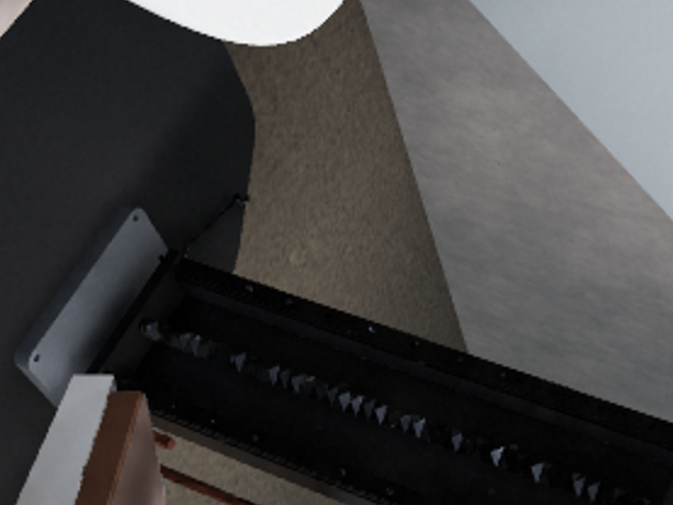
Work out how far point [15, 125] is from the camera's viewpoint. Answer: About 990 mm.
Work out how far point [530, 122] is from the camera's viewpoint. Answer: About 2052 mm.
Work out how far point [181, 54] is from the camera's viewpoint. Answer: About 1138 mm.
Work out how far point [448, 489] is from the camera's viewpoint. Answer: About 973 mm.
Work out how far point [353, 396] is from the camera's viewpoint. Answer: About 1006 mm.
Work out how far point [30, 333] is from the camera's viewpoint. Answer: About 1065 mm.
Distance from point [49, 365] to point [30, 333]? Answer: About 32 mm.
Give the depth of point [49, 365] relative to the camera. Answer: About 1077 mm.
